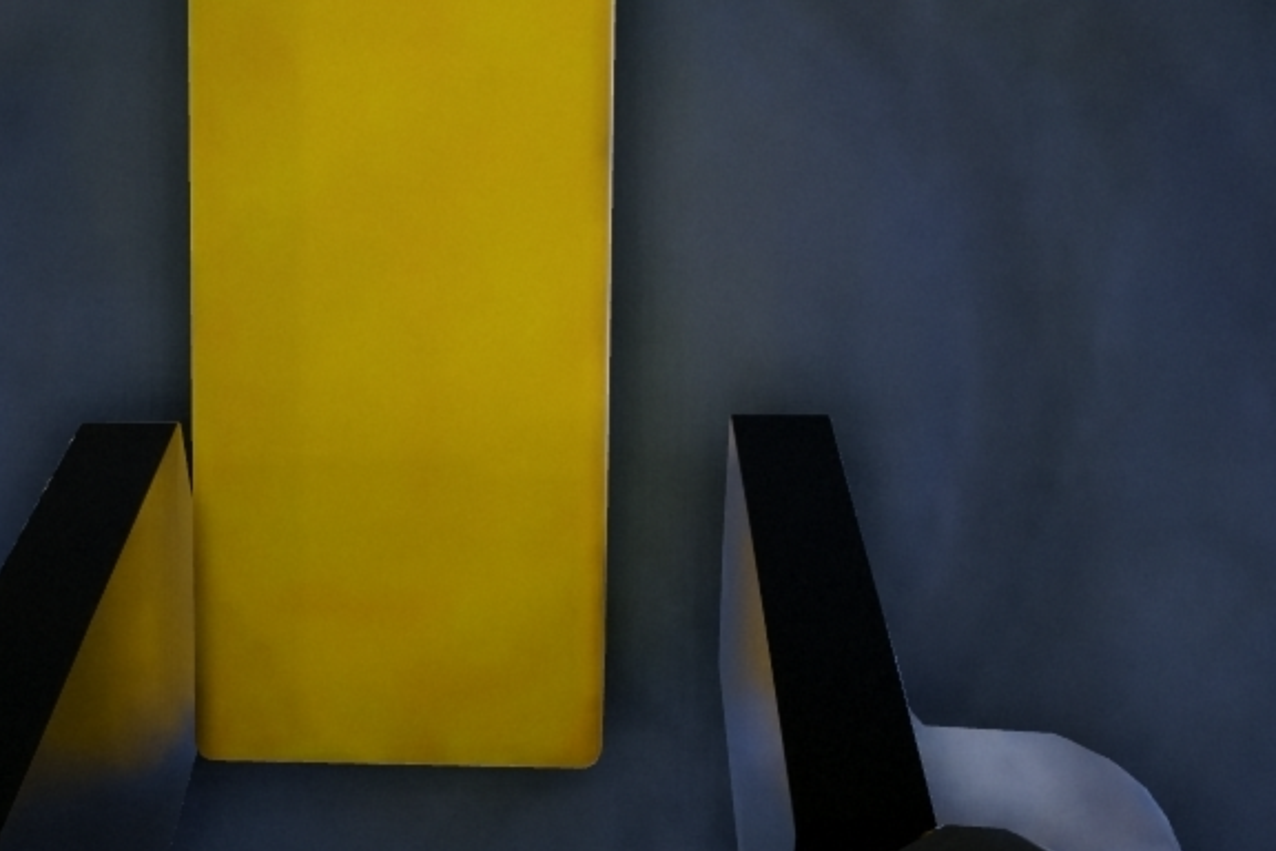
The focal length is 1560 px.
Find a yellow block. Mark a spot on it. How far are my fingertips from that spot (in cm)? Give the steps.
Where the fingertips would meet: pixel (464, 542), depth ≈ 11.2 cm
Yellow block: pixel (457, 592), depth ≈ 9.8 cm
Forward = object depth - fingertip depth = 9.8 - 11.2 = -1.4 cm
Right of the fingertips ≈ 0.1 cm
Down from the fingertips ≈ 0.2 cm
Distance = √(forward² + right² + down²) = √((-1.4)² + 0.1² + 0.2²) = 1.4 cm
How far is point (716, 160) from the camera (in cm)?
12.4
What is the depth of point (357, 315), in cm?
9.7
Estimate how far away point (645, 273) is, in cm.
12.4
